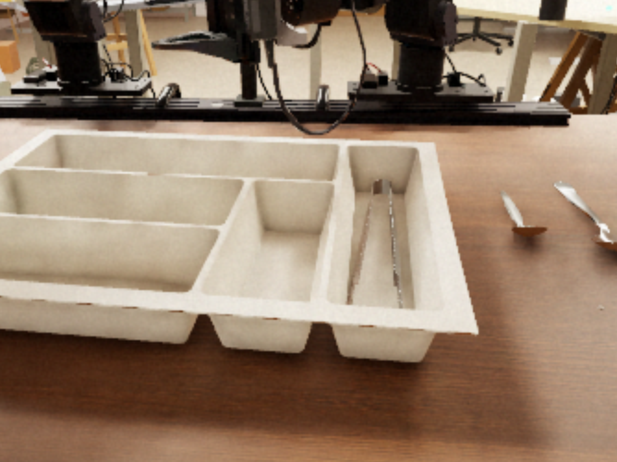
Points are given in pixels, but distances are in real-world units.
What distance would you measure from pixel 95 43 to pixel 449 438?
758mm

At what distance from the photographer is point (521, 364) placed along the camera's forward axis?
16.32 inches

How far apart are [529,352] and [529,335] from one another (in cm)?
2.0

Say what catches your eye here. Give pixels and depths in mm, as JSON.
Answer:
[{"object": "white cutlery tray", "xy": [84, 244], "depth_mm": 492}]

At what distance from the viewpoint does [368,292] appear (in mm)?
485

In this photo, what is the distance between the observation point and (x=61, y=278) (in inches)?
19.59

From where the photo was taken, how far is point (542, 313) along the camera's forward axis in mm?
468

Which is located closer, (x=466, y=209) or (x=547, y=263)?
(x=547, y=263)

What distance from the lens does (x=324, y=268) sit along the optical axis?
425 mm

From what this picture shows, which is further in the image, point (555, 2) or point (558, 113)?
point (555, 2)

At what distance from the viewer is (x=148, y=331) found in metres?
0.419

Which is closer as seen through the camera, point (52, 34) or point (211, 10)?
point (211, 10)

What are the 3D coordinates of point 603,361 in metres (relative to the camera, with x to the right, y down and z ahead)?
(0.195, 0.086, 0.420)

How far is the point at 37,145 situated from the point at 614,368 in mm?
570

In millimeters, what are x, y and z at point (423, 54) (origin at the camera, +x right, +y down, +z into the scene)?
(153, -235, 831)

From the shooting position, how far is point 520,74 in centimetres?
195.3

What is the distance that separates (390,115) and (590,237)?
368 millimetres

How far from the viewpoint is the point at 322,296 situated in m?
0.392
